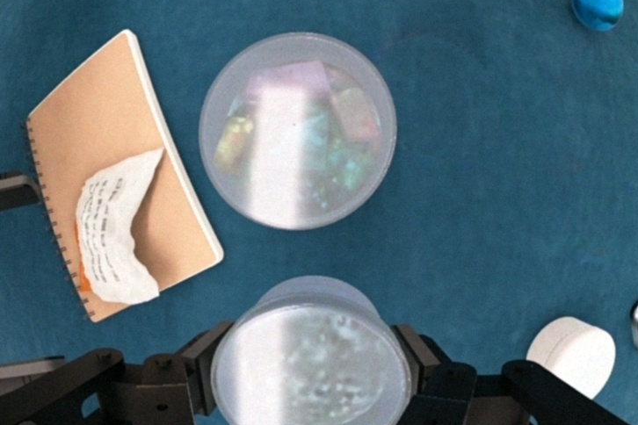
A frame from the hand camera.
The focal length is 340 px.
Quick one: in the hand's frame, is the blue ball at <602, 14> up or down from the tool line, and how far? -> Up 8.2 inches
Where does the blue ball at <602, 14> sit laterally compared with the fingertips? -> Right 9.2 inches
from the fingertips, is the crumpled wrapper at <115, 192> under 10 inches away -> Yes
